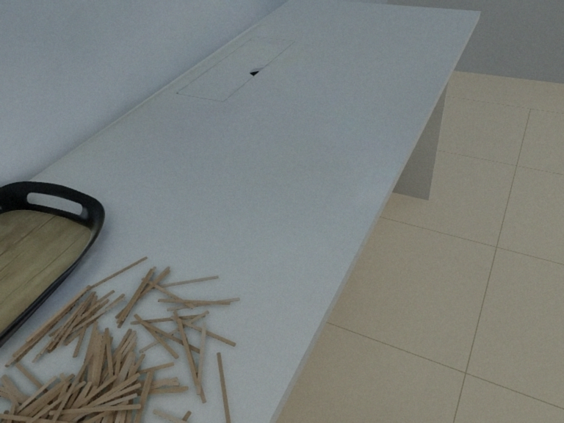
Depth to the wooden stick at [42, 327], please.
673 millimetres
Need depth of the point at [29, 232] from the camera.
855 millimetres
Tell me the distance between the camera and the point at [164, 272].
753 millimetres
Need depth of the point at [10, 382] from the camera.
617 millimetres
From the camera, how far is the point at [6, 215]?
898 millimetres
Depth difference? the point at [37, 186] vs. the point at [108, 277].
141 millimetres
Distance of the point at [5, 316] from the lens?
708 millimetres
